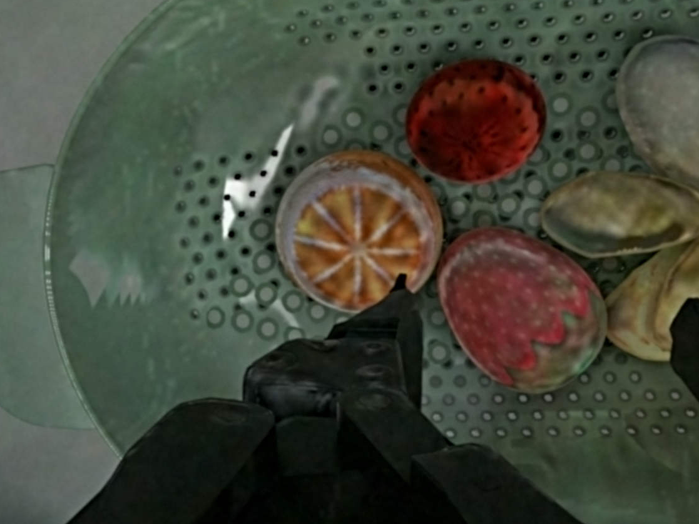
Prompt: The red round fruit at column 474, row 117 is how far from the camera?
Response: The red round fruit at column 474, row 117 sits about 0.240 m away.

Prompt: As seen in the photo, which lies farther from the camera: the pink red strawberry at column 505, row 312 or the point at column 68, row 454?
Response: The farther one is the point at column 68, row 454.

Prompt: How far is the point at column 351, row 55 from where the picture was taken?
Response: About 0.274 m from the camera.

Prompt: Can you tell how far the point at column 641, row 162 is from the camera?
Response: 0.284 m.

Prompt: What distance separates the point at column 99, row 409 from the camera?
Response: 0.225 m, roughly.

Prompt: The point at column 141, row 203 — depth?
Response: Close to 0.261 m.

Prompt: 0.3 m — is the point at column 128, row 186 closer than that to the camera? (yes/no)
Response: yes

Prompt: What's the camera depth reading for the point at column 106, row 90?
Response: 0.204 m or so.

